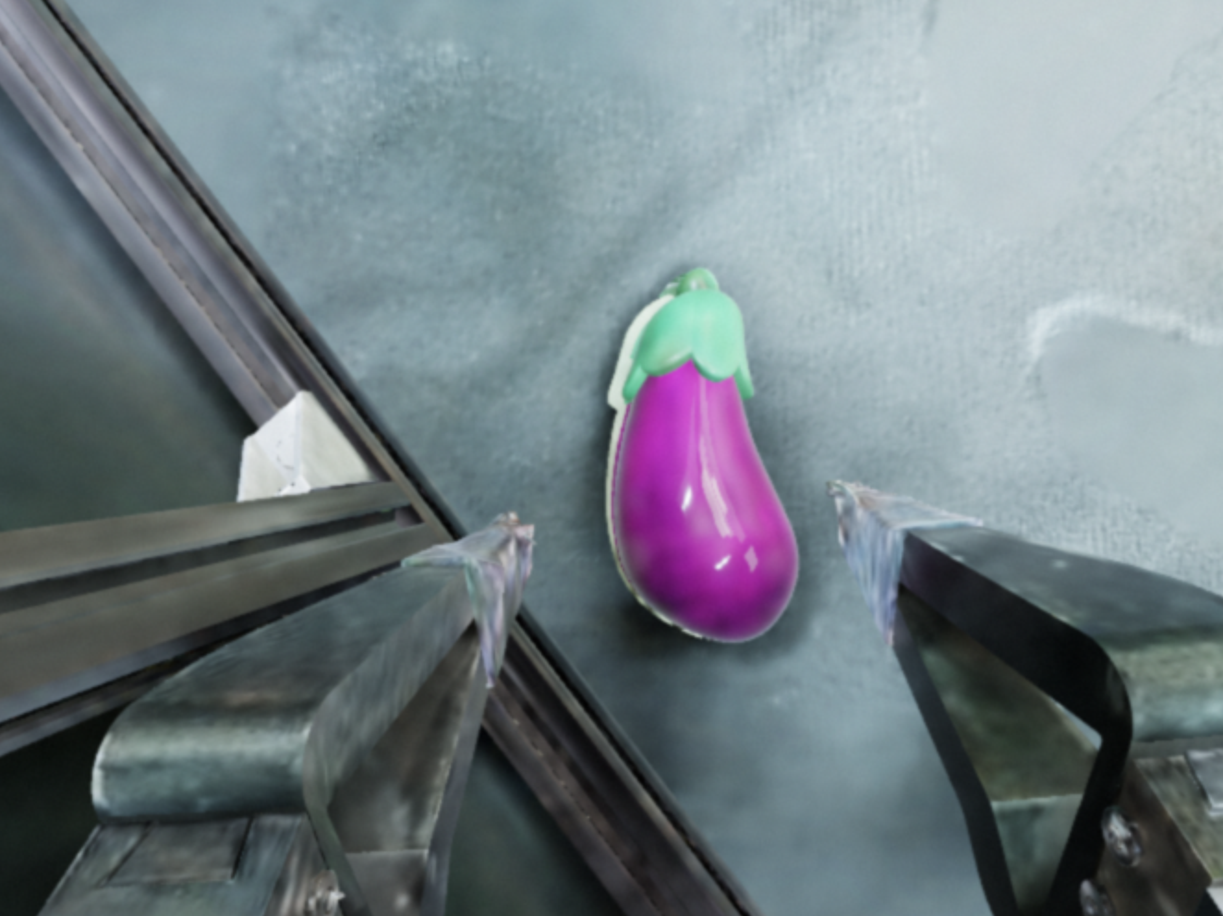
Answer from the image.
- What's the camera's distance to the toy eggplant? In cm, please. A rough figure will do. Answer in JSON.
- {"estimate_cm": 15}
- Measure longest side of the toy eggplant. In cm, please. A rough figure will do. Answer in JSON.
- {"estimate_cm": 8}
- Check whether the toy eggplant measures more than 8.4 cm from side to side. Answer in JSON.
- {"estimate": false}
